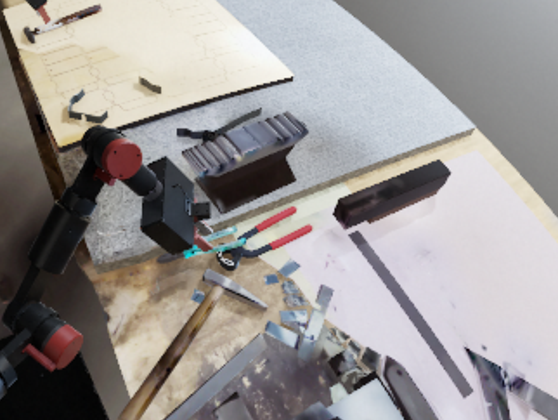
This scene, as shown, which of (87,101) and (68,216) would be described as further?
(87,101)

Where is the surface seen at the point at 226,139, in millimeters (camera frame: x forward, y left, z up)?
(952, 100, 136)

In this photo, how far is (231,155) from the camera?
3.023ft

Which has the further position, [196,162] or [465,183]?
[465,183]

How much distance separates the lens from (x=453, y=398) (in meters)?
0.849

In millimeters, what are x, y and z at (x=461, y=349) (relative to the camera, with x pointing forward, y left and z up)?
(916, -367, -264)

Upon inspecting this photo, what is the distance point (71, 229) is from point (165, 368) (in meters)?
0.292

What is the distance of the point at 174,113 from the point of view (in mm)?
1145

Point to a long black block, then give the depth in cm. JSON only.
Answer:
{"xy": [375, 209], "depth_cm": 100.7}

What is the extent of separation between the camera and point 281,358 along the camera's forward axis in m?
0.844

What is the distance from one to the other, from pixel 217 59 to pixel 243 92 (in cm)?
13.8

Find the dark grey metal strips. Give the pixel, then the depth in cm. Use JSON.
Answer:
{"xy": [551, 410], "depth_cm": 85.1}

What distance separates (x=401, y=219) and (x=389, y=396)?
1.478 ft

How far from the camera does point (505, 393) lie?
2.822ft

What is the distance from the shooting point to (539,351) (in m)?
0.943

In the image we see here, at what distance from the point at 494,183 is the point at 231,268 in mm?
745

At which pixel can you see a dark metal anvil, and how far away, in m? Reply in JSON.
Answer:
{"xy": [238, 183], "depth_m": 1.011}

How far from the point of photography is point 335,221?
1.056m

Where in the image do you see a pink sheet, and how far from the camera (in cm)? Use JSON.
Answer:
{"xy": [467, 280], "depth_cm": 102.1}

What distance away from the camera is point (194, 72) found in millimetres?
1231

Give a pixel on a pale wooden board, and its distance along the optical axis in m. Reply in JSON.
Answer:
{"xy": [205, 56], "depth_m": 1.280}
